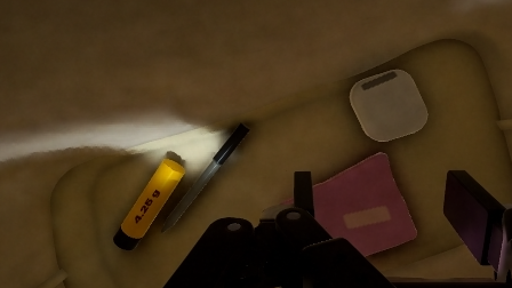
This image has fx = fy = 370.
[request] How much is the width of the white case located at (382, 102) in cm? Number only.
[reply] 3.8
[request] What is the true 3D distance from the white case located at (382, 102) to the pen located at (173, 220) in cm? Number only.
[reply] 15.4
